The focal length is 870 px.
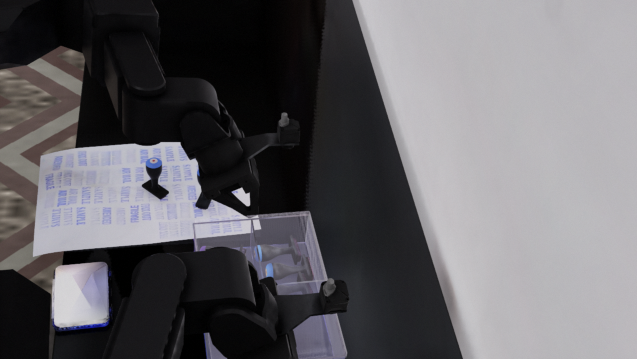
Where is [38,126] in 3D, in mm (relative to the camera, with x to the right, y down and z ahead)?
(-673, -126, 2076)

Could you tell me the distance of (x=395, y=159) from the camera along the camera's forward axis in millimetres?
1351

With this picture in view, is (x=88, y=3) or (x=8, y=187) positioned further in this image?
(x=8, y=187)

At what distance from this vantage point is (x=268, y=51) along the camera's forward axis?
1546 mm

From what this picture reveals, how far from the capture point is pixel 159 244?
117.6cm

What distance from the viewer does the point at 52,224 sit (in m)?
1.189

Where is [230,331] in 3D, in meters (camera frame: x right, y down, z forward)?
(-0.083, 0.144, 0.822)

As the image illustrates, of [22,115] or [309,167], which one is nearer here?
[309,167]

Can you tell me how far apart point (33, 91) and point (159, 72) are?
1.272 m

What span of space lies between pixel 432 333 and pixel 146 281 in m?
0.450

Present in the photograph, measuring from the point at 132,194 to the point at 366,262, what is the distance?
0.349 m

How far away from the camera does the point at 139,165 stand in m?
1.288

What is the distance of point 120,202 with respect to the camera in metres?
1.226

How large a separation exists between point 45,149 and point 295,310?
1.304 meters

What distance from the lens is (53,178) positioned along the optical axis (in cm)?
125.8

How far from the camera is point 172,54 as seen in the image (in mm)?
1516

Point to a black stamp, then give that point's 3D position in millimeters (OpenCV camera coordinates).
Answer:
(155, 188), at (-234, 13, 1236)

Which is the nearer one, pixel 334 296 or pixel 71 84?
pixel 334 296
